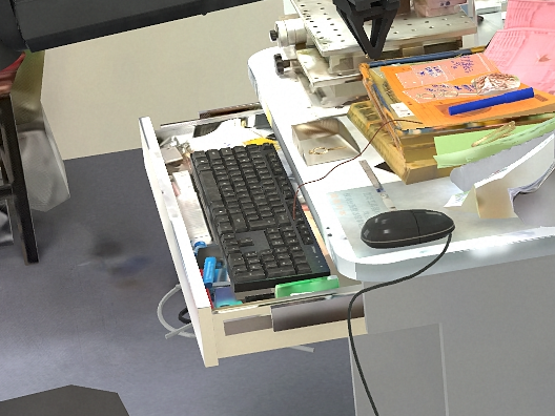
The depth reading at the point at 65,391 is 3.19 m.
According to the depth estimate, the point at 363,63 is 2.76 m from the camera.
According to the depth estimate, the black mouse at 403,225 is 2.35 m from the camera.
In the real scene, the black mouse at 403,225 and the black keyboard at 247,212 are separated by 0.32 m, point to point.
